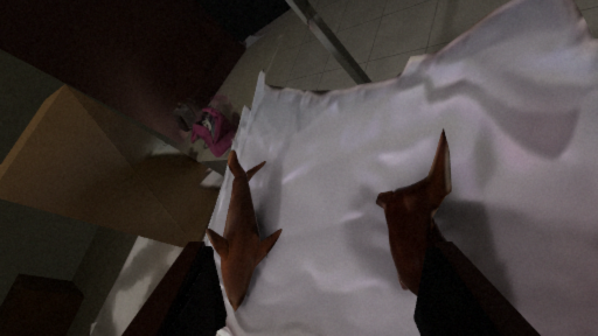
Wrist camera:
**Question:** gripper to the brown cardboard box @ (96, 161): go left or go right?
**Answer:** Left, judging by the image.

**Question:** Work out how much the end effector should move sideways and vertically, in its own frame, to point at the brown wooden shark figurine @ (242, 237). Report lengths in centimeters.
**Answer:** To line the gripper up with the brown wooden shark figurine @ (242, 237) in its own frame, it should move 7.6 centimeters to the left and 15.6 centimeters down.

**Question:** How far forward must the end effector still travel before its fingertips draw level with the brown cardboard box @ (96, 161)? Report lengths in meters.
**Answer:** Something like 0.305 meters.

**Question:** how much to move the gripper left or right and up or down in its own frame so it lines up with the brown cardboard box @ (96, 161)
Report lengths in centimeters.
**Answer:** The gripper should go 27.2 centimeters to the left and 7.4 centimeters down.

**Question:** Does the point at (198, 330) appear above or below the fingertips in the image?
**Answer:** The point at (198, 330) appears below the fingertips in the image.

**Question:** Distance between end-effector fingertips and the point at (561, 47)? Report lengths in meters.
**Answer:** The gap is 0.366 meters.

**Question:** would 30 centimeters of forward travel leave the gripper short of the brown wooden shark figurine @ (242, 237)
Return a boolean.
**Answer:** false

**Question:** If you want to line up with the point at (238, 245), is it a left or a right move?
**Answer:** Left!

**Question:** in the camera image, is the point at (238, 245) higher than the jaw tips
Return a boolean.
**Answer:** True.

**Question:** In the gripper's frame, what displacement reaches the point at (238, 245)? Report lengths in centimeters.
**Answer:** In the gripper's own frame, the offset from the fingertips to the point at (238, 245) is 8.0 centimeters to the left, 16.4 centimeters down and 24.6 centimeters forward.

